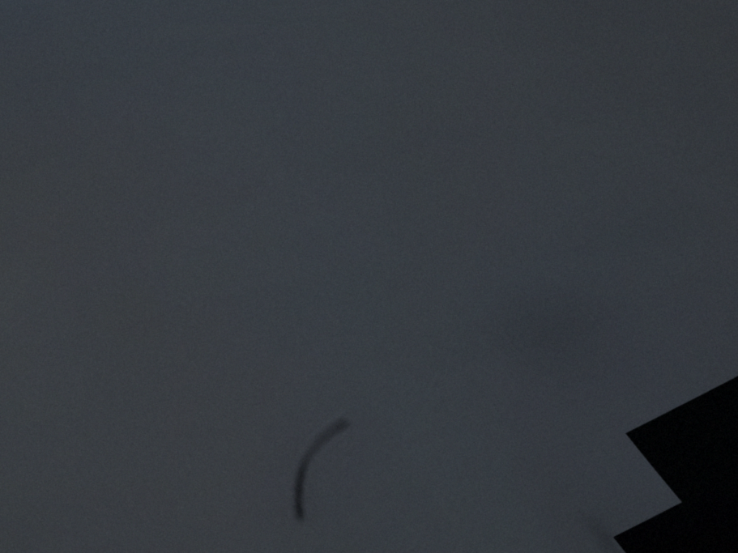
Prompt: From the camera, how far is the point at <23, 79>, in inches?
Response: It's 17.8 in away.

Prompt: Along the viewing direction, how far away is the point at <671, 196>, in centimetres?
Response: 35.1 cm.

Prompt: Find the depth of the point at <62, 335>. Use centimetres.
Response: 33.3 cm.

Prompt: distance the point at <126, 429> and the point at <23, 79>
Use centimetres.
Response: Around 21.9 cm, point to point.

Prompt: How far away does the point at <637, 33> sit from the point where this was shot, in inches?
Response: Somewhere near 16.8 in.

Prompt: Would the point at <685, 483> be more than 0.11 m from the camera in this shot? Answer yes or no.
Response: yes

